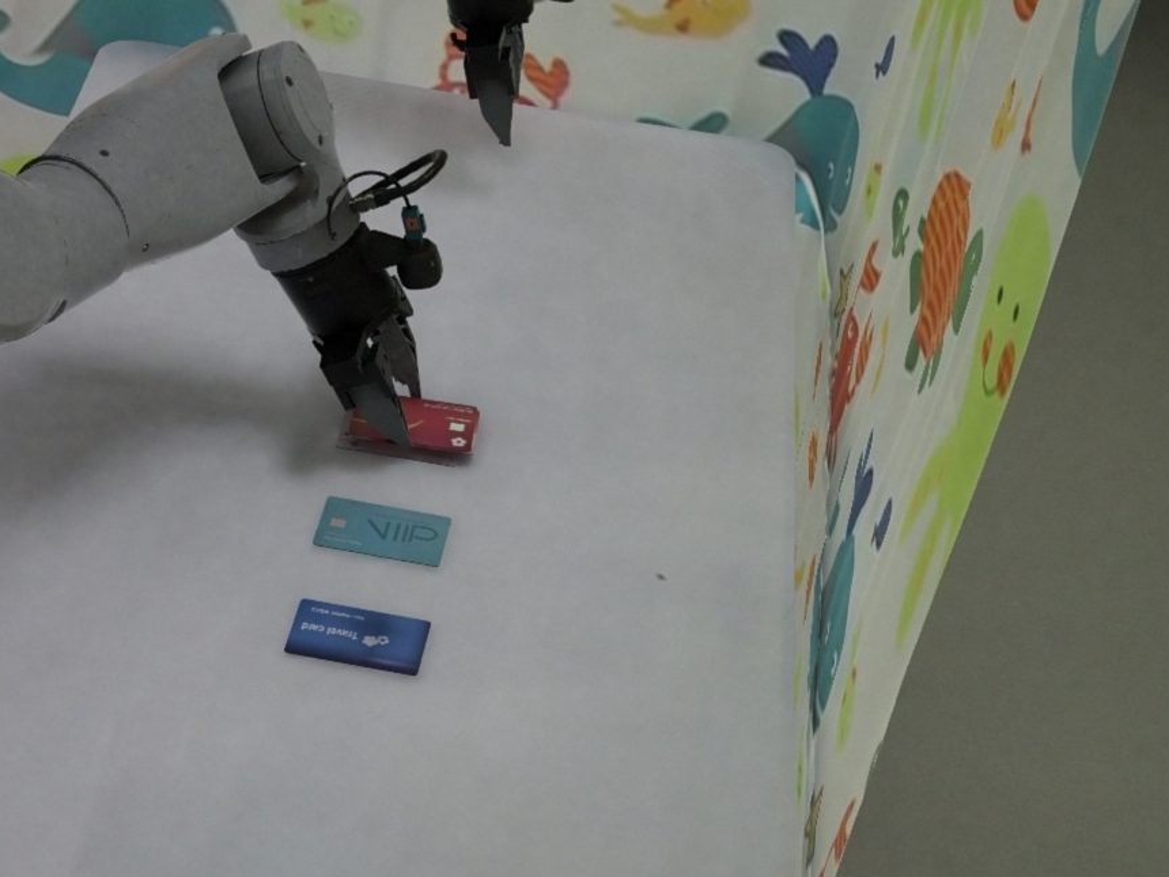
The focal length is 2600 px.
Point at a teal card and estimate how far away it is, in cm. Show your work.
Pixel: (396, 540)
Edge pixels: (319, 520), (445, 542)
Size in the image = √((445 - 319)² + (542 - 520)²) = 128 px
True size ≈ 8.6 cm
Distance from the camera = focal length · true size / size in the image = 2600 · 8.6 / 128 = 174.7 cm
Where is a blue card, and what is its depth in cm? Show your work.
Pixel: (322, 632)
Edge pixels: (292, 625), (423, 648)
Size in the image = √((423 - 292)² + (648 - 625)²) = 133 px
True size ≈ 8.5 cm
Distance from the camera = focal length · true size / size in the image = 2600 · 8.5 / 133 = 166.2 cm
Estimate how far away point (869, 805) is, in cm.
269.0
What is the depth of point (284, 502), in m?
1.75
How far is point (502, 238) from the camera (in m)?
2.05
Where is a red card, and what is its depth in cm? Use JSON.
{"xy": [432, 431], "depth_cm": 181.5}
